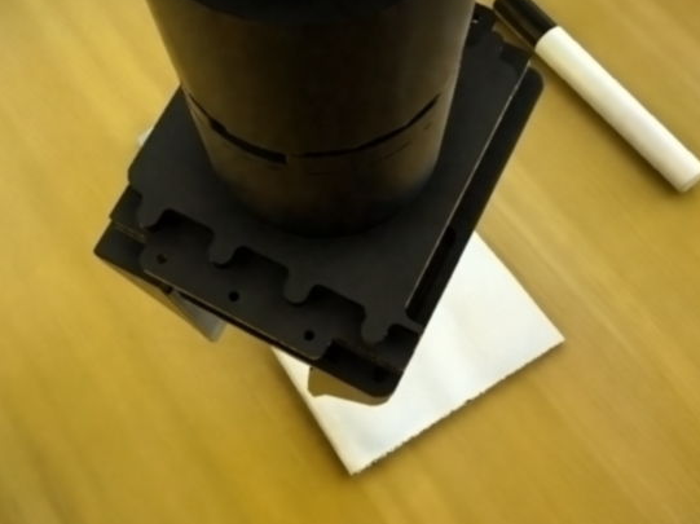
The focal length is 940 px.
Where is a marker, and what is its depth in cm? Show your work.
Location: (625, 108)
Endpoints: (543, 34), (696, 183)
Apparent size = √((696 − 543)² + (183 − 34)²) = 214 px
Physical size ≈ 10.8 cm
Distance from the camera = focal length × physical size / apparent size = 940 × 10.8 / 214 = 47.4 cm
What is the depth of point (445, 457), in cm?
39.6
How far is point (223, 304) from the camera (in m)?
0.221
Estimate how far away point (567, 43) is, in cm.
49.1
